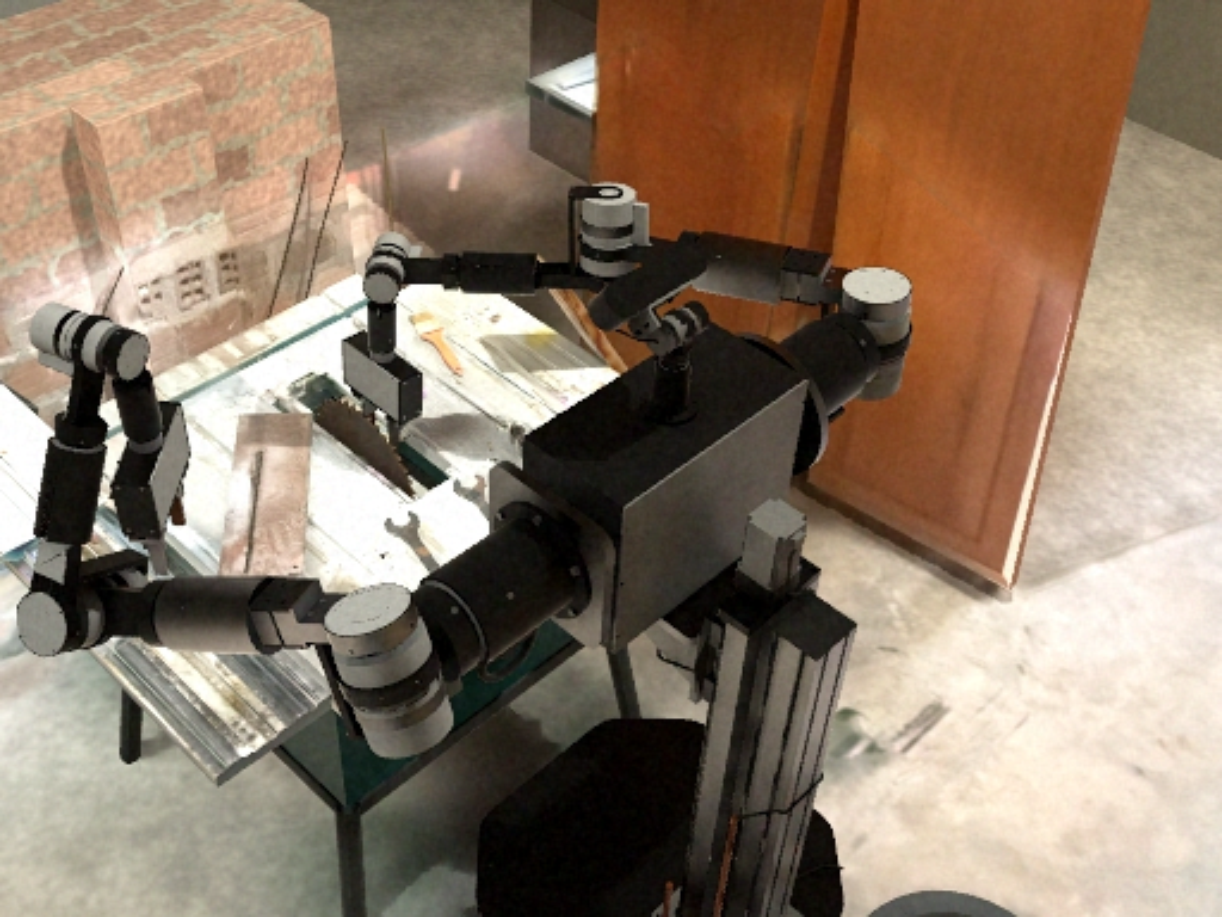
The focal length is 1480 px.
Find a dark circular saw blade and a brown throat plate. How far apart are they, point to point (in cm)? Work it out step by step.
Dark circular saw blade: pixel (371, 442), depth ≈ 230.2 cm
Brown throat plate: pixel (278, 521), depth ≈ 219.4 cm
Gap across the image ≈ 16.9 cm
Depth gap = 230.2 - 219.4 = 10.8 cm
Distance = sqrt(gap across the image^2 + depth gap^2) = sqrt(16.9^2 + 10.8^2) = 20.1 cm
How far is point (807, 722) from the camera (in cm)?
181.6
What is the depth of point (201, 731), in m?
1.962
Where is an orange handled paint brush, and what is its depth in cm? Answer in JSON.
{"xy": [430, 333], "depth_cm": 254.1}
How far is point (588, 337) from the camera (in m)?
2.486
